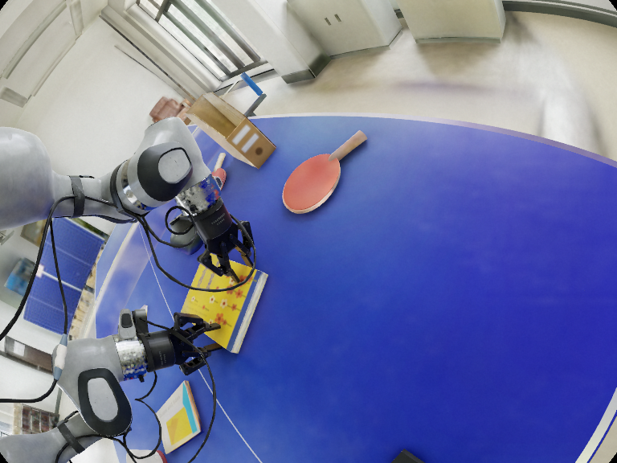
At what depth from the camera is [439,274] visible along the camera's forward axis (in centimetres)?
35.3

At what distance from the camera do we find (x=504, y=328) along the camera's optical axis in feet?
0.860

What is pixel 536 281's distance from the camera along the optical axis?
0.258 meters

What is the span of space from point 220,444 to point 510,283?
2.001 ft

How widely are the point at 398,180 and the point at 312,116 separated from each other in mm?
421

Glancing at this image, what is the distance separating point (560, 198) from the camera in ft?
0.893

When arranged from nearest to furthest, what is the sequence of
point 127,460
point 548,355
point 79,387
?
point 548,355
point 79,387
point 127,460

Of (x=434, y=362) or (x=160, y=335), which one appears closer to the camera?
(x=434, y=362)

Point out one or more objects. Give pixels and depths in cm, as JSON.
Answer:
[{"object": "brown cardboard magazine file", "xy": [215, 124], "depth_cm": 83.3}, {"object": "table tennis paddle", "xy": [301, 200], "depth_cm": 57.8}]

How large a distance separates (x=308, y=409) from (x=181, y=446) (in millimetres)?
408

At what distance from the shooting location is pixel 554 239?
0.260 meters

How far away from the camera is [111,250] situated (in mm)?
1638

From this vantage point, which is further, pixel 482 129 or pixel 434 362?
pixel 482 129

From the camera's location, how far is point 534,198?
302mm

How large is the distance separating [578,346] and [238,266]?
0.652 metres

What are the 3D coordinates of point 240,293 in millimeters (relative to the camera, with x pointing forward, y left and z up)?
(539, 146, -134)

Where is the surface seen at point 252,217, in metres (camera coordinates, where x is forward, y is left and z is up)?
(0.681, 0.148, 0.037)

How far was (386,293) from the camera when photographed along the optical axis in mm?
388
